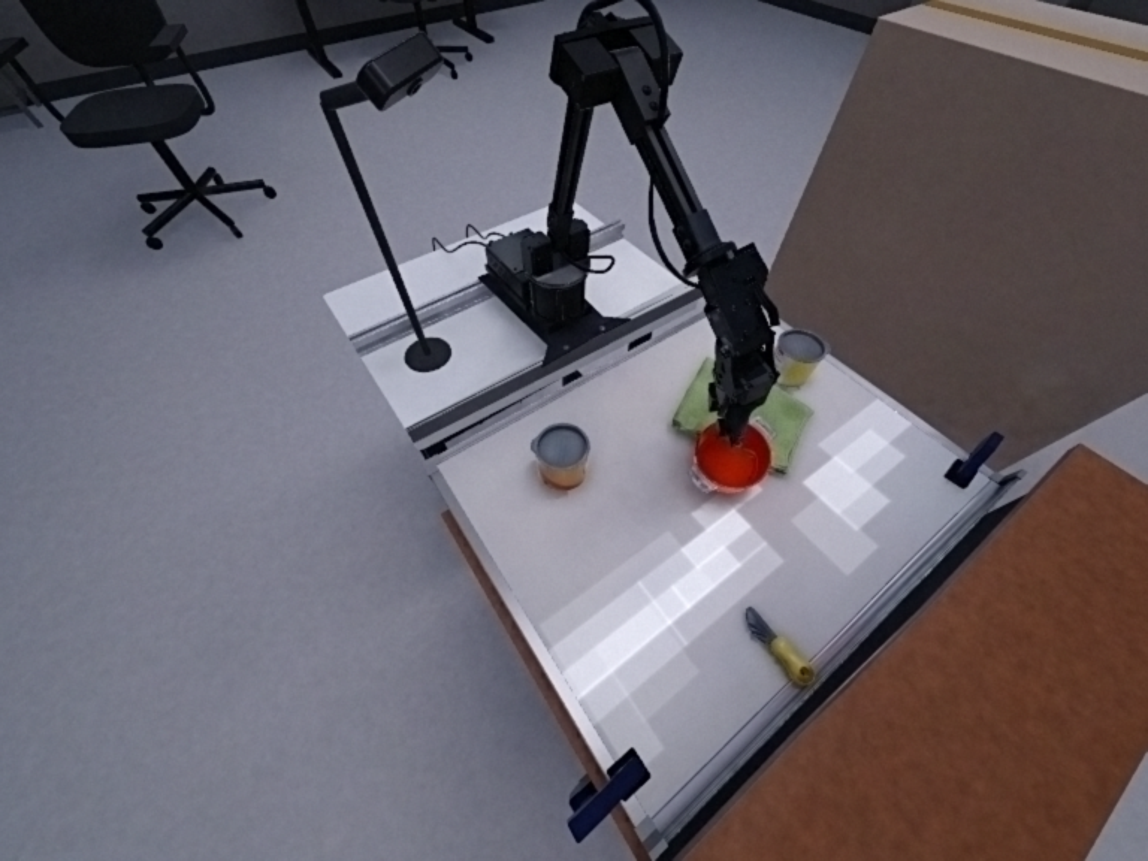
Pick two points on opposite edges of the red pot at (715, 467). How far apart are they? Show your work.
True size ~ 9.3 cm
Edges: (693, 461), (771, 450)
Size in pixels = sqrt((771 - 693)**2 + (461 - 450)**2) = 79 px
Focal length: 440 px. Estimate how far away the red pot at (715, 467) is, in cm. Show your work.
Depth = focal length * true size / size in pixels = 440 * 9.3 / 79 = 51.8 cm
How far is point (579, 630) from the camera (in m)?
0.468
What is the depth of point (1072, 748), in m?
0.332
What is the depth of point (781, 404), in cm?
61.3
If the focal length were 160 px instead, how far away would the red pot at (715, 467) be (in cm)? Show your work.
Depth = focal length * true size / size in pixels = 160 * 9.3 / 79 = 18.8 cm
